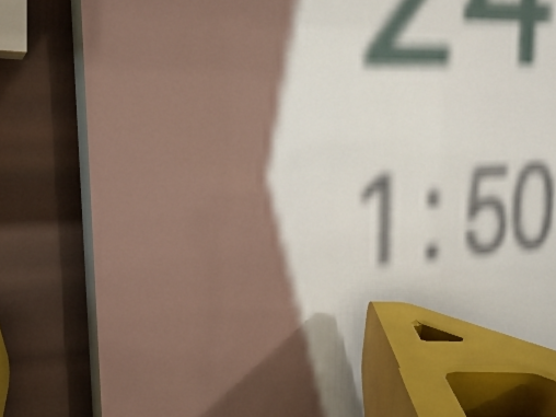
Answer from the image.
The camera is separated from pixel 343,102 by 9.5 cm.
The camera is separated from pixel 419,379 by 6.7 cm.
The camera is separated from pixel 404,112 by 9.9 cm.
The camera is separated from pixel 195,64 by 8.7 cm.
The camera is separated from pixel 481,59 by 10.2 cm.
The camera is separated from pixel 271,248 by 9.5 cm.
Pixel 194,311 is at a depth of 9.2 cm.
